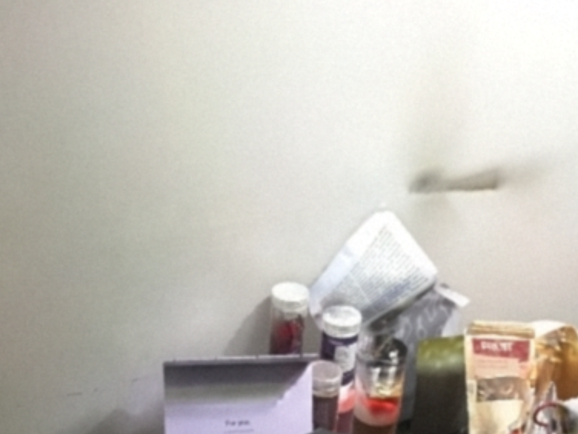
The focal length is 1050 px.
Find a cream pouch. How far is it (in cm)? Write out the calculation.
Pixel: (509, 396)
Edge pixels: (467, 399), (533, 397)
Size in the image = sqrt((533 - 467)^2 + (399 - 397)^2) = 66 px
Actual size: about 10.8 cm
Distance = focal length * actual size / size in the image = 1050 * 10.8 / 66 = 171.8 cm
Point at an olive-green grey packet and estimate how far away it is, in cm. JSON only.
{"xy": [446, 397], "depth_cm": 183.2}
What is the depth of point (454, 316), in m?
1.862
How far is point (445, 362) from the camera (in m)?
1.805
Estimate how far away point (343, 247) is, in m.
1.683
